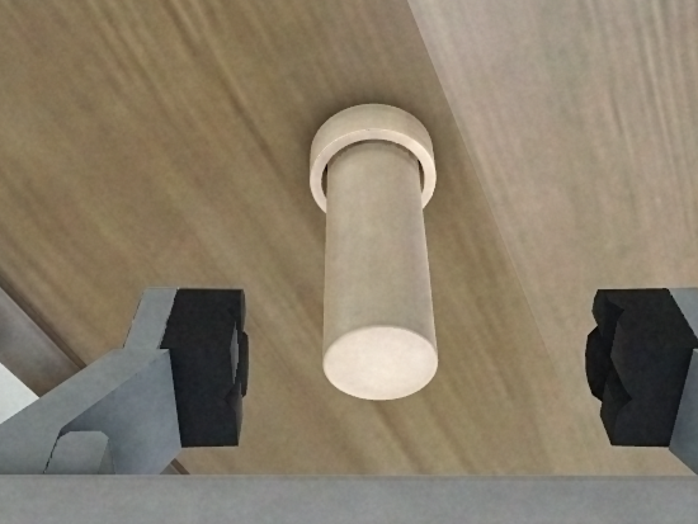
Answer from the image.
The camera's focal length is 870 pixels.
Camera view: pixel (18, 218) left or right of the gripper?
Left
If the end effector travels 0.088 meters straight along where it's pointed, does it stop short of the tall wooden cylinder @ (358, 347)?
No
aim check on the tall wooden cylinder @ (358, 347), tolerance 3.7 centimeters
No
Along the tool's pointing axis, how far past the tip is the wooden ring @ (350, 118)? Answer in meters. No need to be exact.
0.14 meters
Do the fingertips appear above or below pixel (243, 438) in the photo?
Above
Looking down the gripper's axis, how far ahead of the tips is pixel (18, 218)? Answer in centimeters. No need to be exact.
15 centimeters
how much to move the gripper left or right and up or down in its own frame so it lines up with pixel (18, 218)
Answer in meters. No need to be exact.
Left 0.13 meters, down 0.07 meters
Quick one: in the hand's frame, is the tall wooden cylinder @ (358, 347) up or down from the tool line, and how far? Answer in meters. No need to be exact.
Down 0.05 meters
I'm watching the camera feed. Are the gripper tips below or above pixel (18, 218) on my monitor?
Below
